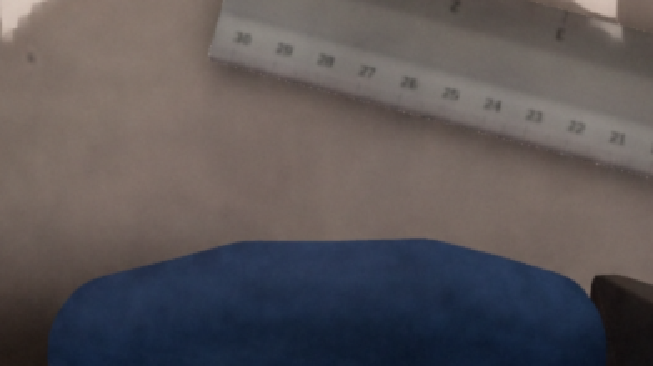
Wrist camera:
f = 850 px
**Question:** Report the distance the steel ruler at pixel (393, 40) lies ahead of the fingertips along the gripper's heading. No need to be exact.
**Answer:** 0.12 m

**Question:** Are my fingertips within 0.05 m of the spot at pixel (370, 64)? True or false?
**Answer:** false

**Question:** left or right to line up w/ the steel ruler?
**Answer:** right

